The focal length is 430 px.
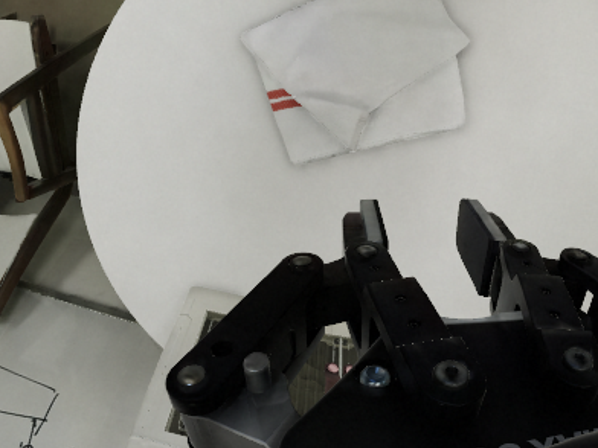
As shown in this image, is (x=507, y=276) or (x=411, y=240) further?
(x=411, y=240)

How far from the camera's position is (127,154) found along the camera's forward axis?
0.538 metres

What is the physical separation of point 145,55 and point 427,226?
42.1cm

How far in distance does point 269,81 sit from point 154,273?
0.345m

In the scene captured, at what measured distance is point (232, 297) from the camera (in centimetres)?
62.9

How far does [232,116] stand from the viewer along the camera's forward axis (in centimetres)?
50.1

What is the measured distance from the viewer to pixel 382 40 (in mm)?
429

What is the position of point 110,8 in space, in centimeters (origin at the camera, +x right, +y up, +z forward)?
(-58.5, 65.0, 111.0)

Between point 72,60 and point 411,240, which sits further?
point 72,60

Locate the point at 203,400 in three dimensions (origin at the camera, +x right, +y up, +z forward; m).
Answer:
(-0.018, -0.033, 0.074)

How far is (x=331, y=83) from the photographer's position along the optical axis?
1.505 ft

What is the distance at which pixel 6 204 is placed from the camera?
3.963 feet

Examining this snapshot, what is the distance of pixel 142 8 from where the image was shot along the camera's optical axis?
17.34 inches

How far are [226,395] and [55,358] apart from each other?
90.5 centimetres

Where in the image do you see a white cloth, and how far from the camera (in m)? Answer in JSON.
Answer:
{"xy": [324, 73], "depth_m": 0.455}

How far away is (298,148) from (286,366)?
420 mm

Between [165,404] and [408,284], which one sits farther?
[165,404]

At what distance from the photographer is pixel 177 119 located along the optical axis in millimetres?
508
